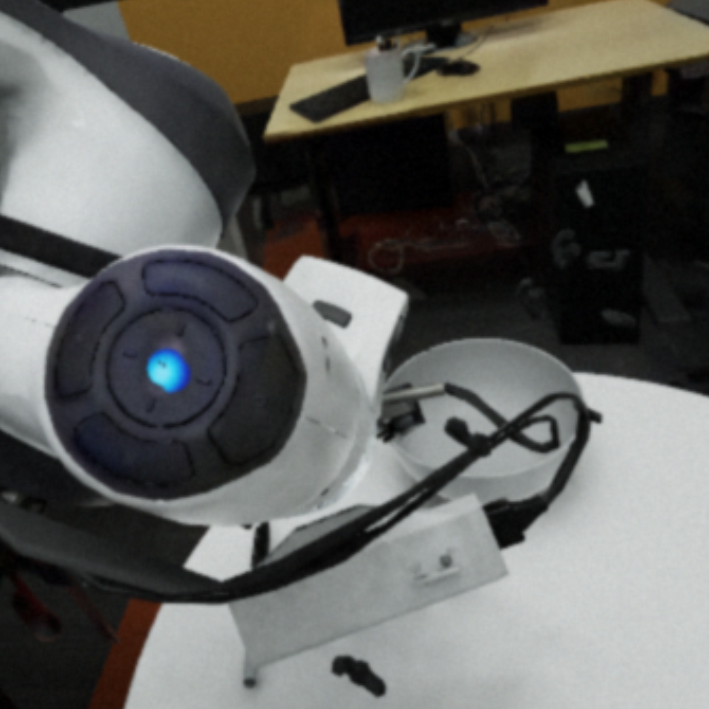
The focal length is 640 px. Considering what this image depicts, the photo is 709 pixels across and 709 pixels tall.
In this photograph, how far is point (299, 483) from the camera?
0.653 ft

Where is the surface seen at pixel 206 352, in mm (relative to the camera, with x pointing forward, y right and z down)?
(170, -40, -1)

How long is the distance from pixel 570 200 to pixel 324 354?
1.507 meters

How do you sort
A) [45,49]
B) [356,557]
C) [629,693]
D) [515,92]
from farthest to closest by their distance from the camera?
[515,92] → [629,693] → [356,557] → [45,49]

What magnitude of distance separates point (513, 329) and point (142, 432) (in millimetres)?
1833

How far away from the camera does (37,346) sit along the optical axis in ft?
0.592

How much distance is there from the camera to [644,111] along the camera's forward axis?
68.99 inches

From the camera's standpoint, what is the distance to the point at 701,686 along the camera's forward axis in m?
0.435

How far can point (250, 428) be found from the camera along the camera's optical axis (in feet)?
0.558

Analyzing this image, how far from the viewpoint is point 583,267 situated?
1662 millimetres

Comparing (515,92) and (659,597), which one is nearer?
(659,597)

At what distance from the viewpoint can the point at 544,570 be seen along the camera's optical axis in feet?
1.674

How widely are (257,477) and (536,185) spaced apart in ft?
5.952

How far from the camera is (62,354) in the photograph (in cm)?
16.9

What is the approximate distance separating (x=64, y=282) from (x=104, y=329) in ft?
0.201

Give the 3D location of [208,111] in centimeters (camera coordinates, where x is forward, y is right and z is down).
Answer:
(23.7, -5.7, -9.6)

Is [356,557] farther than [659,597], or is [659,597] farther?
[659,597]
